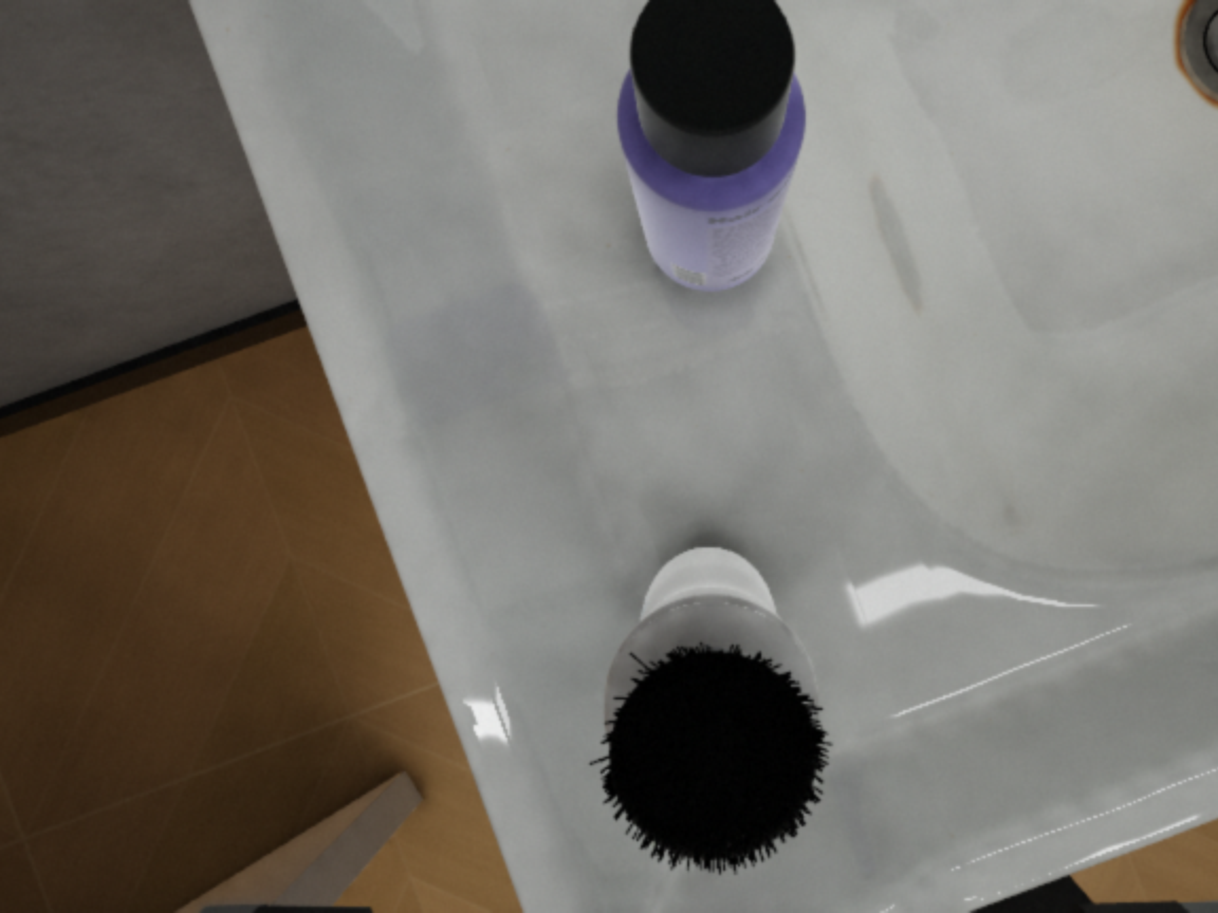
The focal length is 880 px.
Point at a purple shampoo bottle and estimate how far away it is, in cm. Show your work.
Pixel: (700, 220)
Opposite edges: (630, 178), (790, 182)
Apparent span = sqrt((790 - 630)^2 + (182 - 178)^2) = 160 px
Real span: about 3.5 cm
Distance = focal length * real span / apparent span = 880 * 3.5 / 160 = 19.2 cm
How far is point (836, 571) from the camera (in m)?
0.279
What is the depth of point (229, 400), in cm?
100.4
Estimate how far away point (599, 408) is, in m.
0.278
